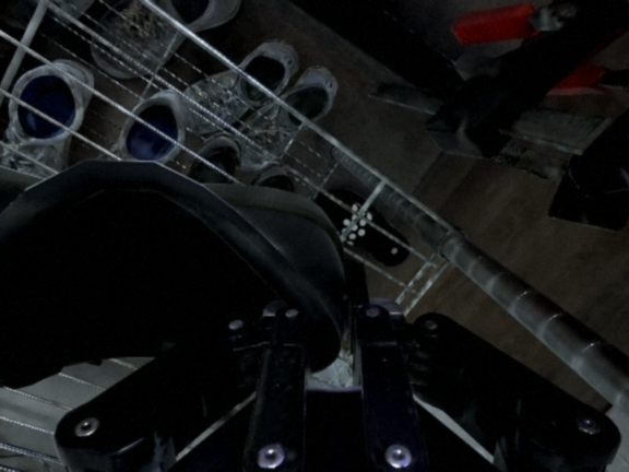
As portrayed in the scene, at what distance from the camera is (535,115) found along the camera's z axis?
18.3 centimetres

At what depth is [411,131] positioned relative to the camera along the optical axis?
88.8 centimetres

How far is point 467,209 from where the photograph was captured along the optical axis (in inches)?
39.21

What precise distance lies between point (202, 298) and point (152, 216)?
4.9 centimetres

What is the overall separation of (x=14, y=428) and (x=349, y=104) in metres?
0.750

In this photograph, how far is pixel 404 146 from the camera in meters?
0.899

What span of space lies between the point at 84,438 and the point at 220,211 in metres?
0.077

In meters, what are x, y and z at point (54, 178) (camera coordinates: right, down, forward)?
(-0.084, -0.018, 0.129)

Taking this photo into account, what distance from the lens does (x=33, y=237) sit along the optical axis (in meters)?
0.126

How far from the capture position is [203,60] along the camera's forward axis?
0.769m

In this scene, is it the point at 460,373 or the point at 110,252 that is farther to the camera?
the point at 110,252

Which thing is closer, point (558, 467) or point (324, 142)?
point (558, 467)

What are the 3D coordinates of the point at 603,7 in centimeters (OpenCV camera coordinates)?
(13.5, -10.7, 18.2)

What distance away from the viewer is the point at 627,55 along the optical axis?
91.0cm

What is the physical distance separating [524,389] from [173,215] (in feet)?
0.502

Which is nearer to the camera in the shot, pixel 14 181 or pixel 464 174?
pixel 14 181

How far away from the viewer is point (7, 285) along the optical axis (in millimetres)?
185
